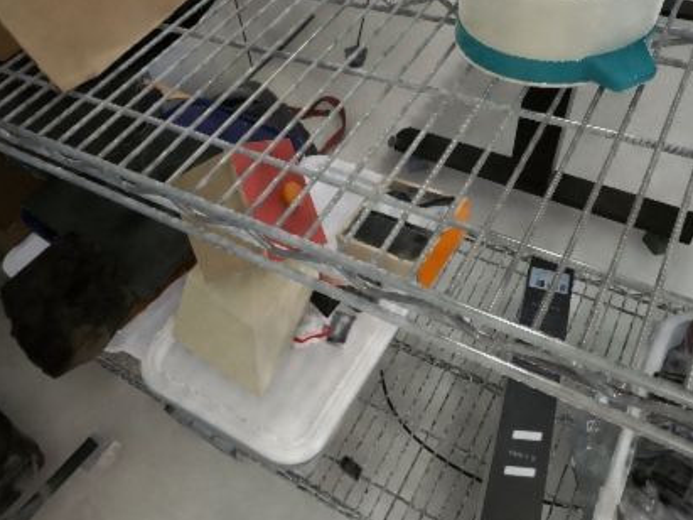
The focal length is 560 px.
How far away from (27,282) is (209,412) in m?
0.282

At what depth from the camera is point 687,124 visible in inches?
53.14

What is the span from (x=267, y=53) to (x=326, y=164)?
0.432 feet

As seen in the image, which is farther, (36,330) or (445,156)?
(36,330)

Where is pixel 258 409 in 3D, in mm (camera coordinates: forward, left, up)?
(692, 110, -186)

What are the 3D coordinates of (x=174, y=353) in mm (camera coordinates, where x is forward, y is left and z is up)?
(747, 234, -127)

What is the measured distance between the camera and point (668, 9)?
1527 mm

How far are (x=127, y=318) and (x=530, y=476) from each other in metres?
0.540

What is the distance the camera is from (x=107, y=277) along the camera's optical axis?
0.706 m

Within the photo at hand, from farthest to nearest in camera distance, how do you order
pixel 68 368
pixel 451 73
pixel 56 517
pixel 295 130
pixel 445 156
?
pixel 451 73, pixel 295 130, pixel 56 517, pixel 68 368, pixel 445 156

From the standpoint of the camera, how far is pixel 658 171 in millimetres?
1267

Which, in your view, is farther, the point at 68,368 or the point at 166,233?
the point at 166,233

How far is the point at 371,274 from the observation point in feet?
0.894

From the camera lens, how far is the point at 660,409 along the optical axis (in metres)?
0.237

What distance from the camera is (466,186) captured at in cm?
30.6

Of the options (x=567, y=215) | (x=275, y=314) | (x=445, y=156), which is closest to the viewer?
(x=445, y=156)

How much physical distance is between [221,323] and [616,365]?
0.490 meters

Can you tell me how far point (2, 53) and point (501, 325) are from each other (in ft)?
1.433

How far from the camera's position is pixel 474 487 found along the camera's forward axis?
35.10 inches

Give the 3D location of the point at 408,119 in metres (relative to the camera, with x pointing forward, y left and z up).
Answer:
(1.457, -0.160, 0.364)

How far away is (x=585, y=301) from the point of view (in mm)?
1081

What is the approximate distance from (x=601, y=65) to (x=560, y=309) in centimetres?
51.6

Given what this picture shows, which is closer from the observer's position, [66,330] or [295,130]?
[66,330]
